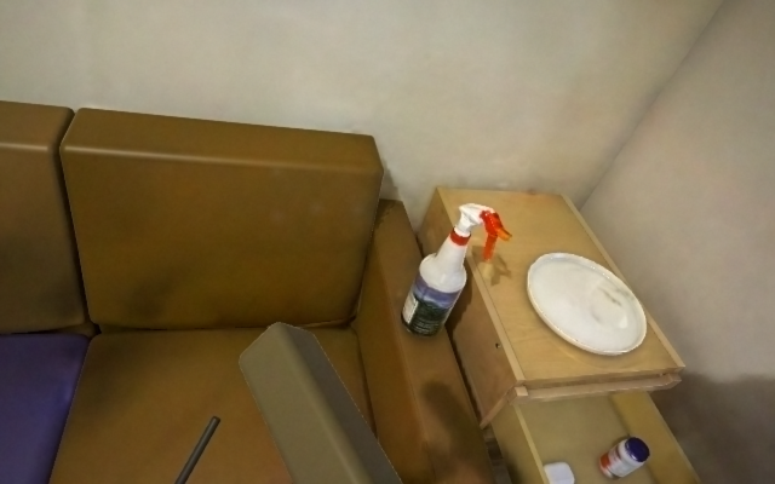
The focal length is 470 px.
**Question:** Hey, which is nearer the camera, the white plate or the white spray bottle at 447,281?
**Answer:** white spray bottle

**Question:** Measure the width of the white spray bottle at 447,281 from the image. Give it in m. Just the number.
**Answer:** 0.084

